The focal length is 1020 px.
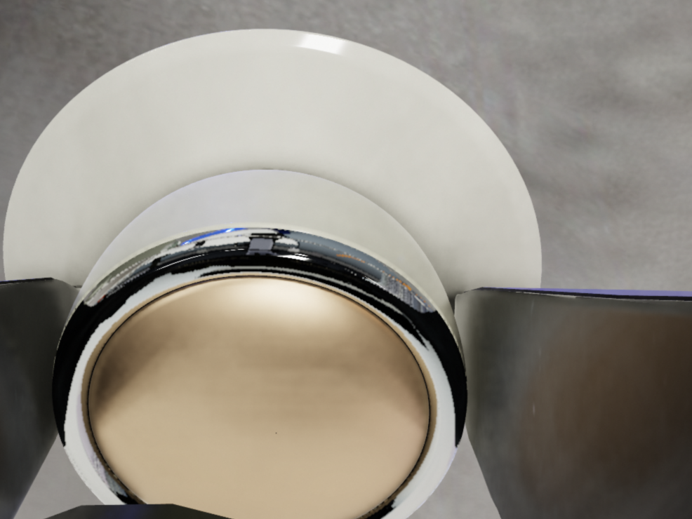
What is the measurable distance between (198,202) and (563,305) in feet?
0.136

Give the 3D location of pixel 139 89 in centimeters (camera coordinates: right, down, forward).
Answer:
(-2.4, -2.0, 11.8)

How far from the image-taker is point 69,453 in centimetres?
11.3

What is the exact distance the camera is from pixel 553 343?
0.088m

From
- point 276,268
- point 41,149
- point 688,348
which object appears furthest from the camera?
point 41,149

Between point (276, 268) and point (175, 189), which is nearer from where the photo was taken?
point (276, 268)

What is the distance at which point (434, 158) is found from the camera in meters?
0.122

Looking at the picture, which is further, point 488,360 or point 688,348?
point 488,360

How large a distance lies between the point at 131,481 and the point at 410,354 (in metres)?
0.035

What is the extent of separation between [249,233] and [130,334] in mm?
17

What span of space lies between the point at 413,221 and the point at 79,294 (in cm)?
4.1

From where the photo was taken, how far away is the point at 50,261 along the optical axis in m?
0.130

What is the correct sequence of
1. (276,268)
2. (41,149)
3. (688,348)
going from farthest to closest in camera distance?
(41,149), (276,268), (688,348)

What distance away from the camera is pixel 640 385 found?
71 millimetres

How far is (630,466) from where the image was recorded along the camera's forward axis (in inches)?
2.89

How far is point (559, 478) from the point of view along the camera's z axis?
0.088 meters

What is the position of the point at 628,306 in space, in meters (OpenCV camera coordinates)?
(0.020, 0.003, 0.072)

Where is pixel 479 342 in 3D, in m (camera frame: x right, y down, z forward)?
(0.015, 0.009, 0.112)

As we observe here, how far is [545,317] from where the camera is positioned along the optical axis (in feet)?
0.296

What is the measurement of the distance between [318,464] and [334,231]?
0.026 meters

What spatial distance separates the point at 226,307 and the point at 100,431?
0.022m

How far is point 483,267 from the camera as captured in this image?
0.428 ft
